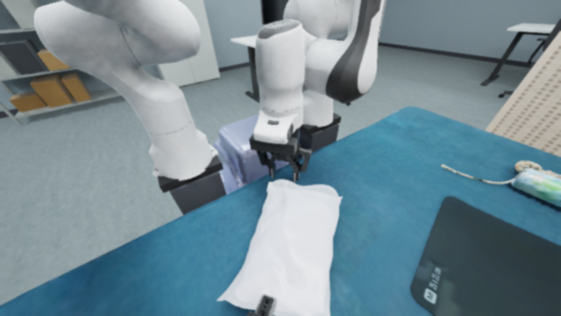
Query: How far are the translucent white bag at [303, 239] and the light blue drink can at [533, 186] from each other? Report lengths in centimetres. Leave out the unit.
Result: 58.1
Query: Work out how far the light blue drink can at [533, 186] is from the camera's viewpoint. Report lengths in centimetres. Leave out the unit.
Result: 46.1
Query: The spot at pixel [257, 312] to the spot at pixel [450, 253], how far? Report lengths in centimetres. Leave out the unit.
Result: 39.2
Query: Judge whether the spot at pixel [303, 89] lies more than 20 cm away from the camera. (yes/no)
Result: yes
